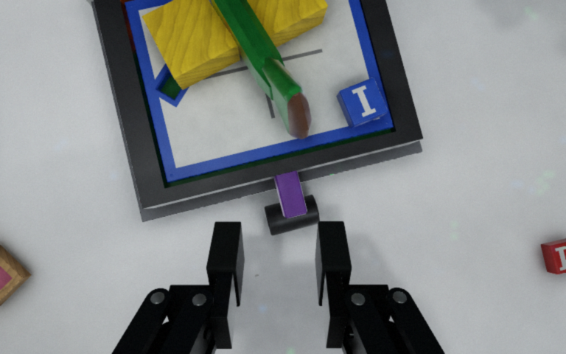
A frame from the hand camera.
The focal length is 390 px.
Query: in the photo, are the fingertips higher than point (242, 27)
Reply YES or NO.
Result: NO.
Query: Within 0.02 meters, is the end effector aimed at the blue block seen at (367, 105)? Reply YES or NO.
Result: NO
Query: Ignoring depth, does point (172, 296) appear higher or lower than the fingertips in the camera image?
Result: Point (172, 296) is lower in the camera image.
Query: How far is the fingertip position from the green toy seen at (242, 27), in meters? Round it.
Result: I'd put it at 0.08 meters.
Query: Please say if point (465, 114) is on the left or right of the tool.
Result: Hmm, right.
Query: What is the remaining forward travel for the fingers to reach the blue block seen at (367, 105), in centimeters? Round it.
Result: Roughly 6 centimeters ahead of the tips.
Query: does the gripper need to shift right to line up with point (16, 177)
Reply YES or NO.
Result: NO
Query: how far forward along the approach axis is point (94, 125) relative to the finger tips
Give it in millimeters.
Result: 96 millimeters forward.
